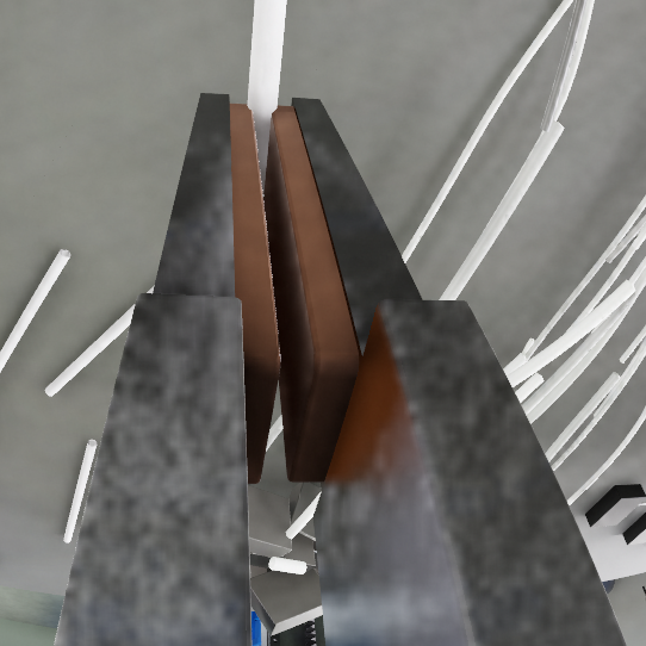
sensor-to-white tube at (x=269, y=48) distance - 6.5 cm
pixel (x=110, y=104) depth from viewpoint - 14.0 cm
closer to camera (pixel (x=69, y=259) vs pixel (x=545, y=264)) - pixel (x=69, y=259)
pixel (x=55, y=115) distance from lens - 13.9 cm
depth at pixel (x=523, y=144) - 16.6 cm
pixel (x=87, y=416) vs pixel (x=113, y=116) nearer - pixel (x=113, y=116)
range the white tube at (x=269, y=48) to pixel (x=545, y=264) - 15.6 cm
